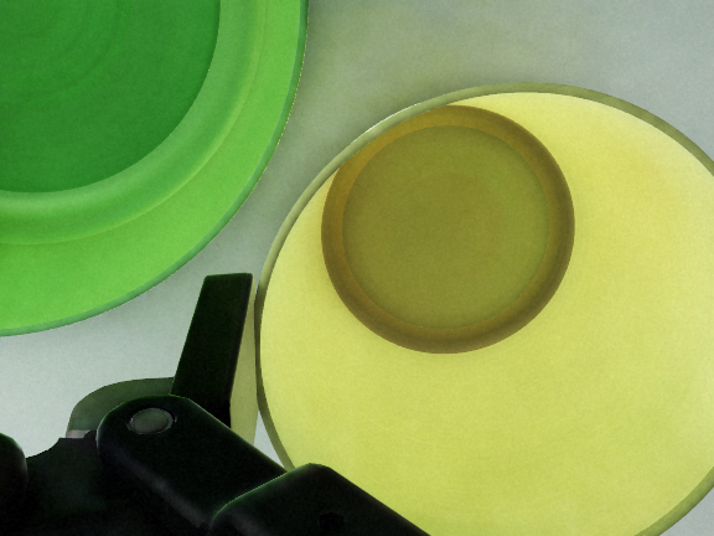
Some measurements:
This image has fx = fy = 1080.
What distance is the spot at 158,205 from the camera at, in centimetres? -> ~22.6 centimetres
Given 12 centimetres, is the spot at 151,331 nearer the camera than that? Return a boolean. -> false
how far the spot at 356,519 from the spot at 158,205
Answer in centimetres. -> ~14.5 centimetres
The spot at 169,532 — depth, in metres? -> ~0.113 metres
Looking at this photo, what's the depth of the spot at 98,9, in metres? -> ~0.222 metres
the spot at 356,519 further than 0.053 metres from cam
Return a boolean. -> true
